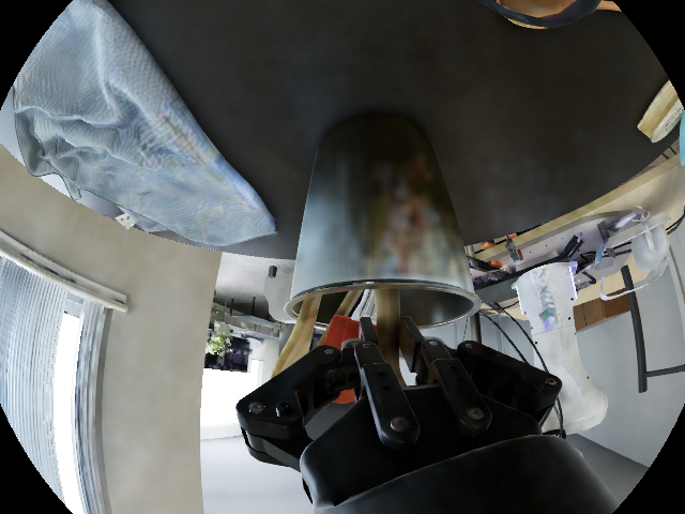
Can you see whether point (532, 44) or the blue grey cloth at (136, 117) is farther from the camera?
the blue grey cloth at (136, 117)
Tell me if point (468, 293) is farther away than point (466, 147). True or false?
false
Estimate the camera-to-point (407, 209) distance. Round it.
about 15 centimetres
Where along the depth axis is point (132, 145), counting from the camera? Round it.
about 19 centimetres
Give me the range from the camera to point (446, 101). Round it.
about 18 centimetres
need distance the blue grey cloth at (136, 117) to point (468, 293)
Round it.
about 31 centimetres
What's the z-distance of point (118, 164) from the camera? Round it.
about 21 centimetres
